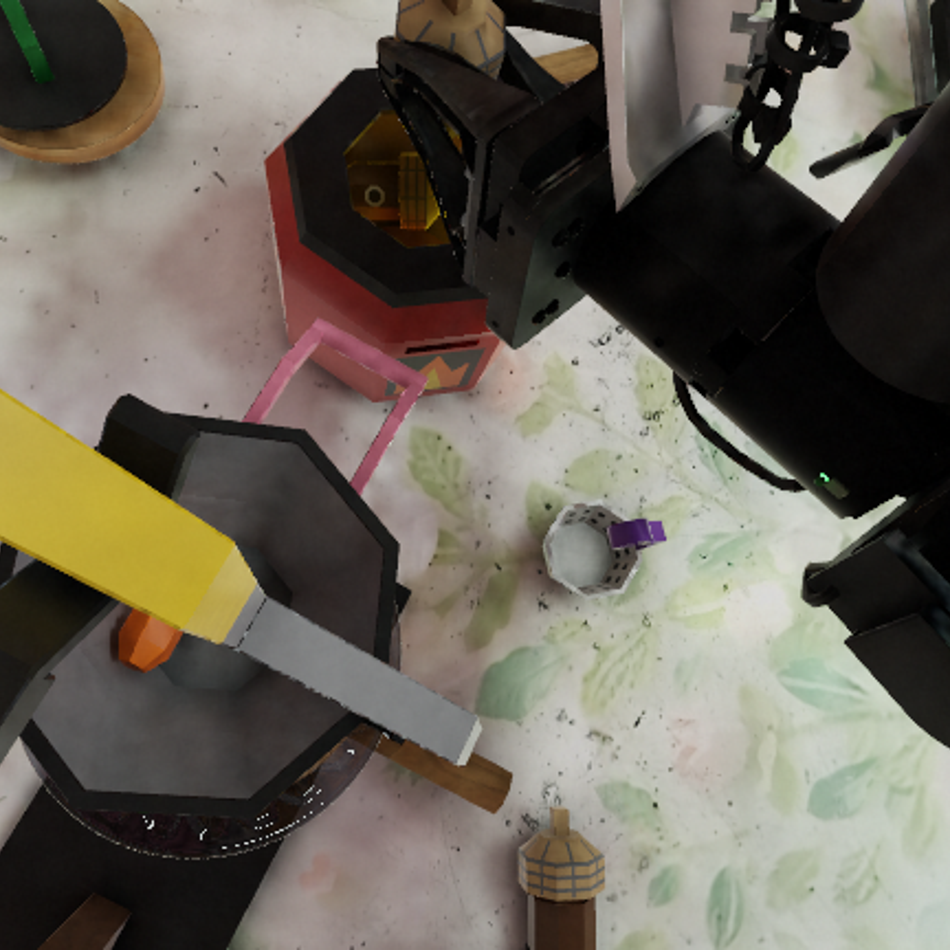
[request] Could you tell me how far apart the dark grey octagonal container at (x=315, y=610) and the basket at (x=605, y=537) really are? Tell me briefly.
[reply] 24.0 centimetres or so.
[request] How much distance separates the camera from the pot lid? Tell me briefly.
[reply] Looks like 38.0 centimetres.
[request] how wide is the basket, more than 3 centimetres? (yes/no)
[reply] yes
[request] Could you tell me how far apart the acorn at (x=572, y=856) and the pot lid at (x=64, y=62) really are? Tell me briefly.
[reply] ~44.8 centimetres
